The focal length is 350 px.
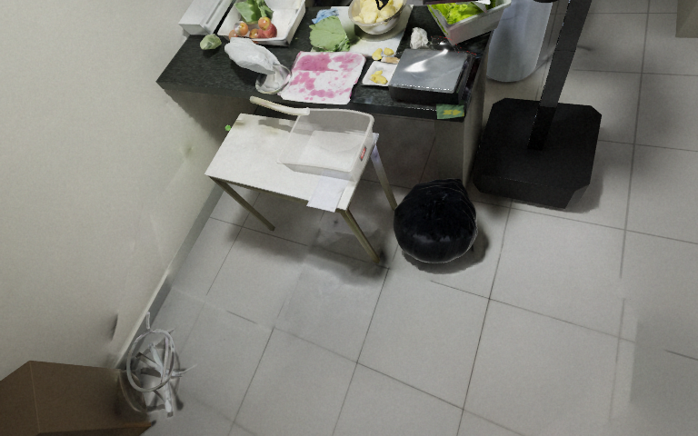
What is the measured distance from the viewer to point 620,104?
2.319 metres

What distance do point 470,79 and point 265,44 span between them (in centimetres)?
120.9

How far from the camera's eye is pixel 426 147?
2.574 meters

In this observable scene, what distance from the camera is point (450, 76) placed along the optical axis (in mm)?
1429

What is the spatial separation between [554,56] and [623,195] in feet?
3.485

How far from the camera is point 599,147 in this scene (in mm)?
2225

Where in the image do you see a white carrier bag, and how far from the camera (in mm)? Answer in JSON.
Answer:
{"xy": [235, 52], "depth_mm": 1809}

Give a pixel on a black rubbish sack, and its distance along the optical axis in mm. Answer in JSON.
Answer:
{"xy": [451, 229], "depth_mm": 1846}

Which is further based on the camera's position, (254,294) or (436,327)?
(254,294)

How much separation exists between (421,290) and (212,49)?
196.9 cm

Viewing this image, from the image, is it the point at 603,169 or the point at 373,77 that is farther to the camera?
the point at 603,169

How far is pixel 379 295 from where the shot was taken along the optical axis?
217.9 centimetres

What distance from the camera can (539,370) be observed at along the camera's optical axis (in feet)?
5.868

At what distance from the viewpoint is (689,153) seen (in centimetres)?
206.2

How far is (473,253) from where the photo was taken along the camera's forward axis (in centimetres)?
213.8

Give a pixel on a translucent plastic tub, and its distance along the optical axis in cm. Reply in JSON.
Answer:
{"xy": [346, 132], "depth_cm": 178.9}

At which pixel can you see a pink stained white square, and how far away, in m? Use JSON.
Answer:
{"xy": [338, 70], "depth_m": 1.760}

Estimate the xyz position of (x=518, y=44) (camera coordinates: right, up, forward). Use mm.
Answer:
(1122, 1152, 2324)

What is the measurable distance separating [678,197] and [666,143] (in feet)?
1.219

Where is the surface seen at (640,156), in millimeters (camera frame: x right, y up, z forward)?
(1769, 373, 2131)

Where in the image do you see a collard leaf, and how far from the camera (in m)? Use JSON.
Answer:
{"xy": [328, 34], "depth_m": 1.860}

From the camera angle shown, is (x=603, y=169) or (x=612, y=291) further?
(x=603, y=169)
